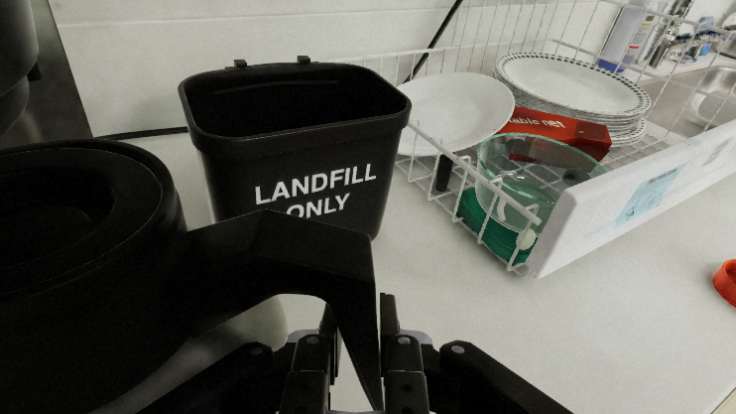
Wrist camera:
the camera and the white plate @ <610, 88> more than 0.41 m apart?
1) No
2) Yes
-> 2) Yes
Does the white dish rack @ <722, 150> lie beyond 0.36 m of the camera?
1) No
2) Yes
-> 2) Yes
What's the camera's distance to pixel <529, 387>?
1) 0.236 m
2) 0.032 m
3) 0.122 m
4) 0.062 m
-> 3) 0.122 m
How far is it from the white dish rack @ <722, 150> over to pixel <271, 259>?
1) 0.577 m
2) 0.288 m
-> 1) 0.577 m
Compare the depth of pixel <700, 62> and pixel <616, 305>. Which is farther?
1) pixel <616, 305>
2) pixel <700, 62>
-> 2) pixel <700, 62>
